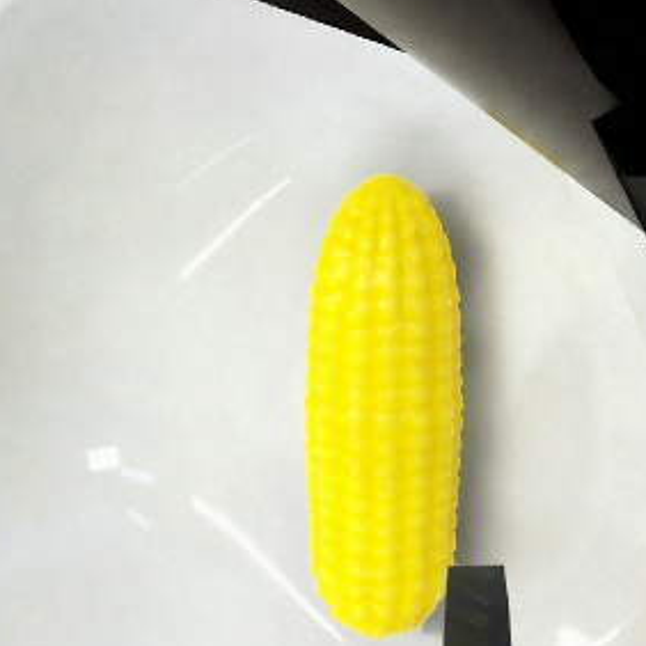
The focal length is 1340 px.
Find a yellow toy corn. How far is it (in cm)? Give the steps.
Location: (383, 528)
Edge pixels: (382, 174), (382, 639)
Size in the image = 639 − 174 = 465 px
True size ≈ 8.8 cm
Depth = focal length × true size / size in the image = 1340 × 8.8 / 465 = 25.4 cm
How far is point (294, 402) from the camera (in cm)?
29.4
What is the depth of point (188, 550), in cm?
30.0
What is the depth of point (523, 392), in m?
0.254
